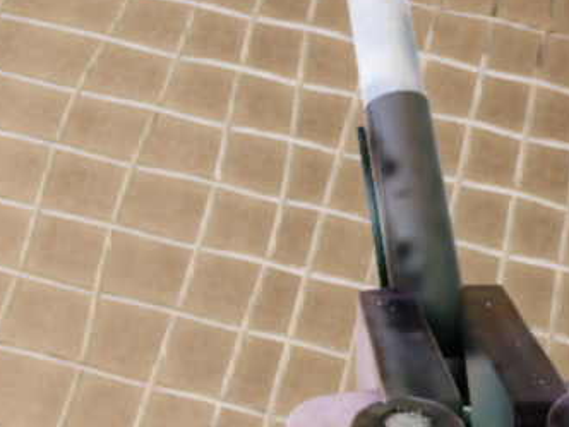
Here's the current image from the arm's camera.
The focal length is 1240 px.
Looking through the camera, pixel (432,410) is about 126 mm away.
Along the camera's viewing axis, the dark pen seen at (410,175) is 171 mm out.
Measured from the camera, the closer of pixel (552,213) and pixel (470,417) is pixel (470,417).
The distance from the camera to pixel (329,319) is 224 mm.
